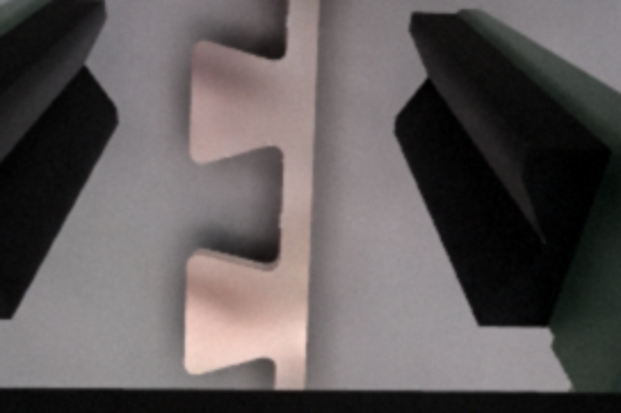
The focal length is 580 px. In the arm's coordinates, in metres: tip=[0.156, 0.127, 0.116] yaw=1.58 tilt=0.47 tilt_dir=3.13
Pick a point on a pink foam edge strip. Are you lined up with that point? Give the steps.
Pink foam edge strip: pixel (265, 101)
Where the gripper would land: (258, 82)
Error right in the picture: about 0.001 m
Error up in the picture: about -0.004 m
Picture right, in the arm's axes = (cos(yaw), sin(yaw)) = (cos(1.58), sin(1.58)) = (-0.009, 1.000)
Picture up, in the arm's axes = (-sin(yaw), cos(yaw)) = (-1.000, -0.009)
Move = error right * picture right + error up * picture up = 0.001 * (-0.009, 1.000) + (-0.004) * (-1.000, -0.009) = (0.004, 0.001) m
Target = tip + move = (0.156, 0.127) + (0.004, 0.001) = (0.160, 0.128) m
Distance to move = sqrt(0.004^2 + 0.001^2) = 0.004 m
Lined up (within 0.02 m)? 0.004 < 0.02, so yes
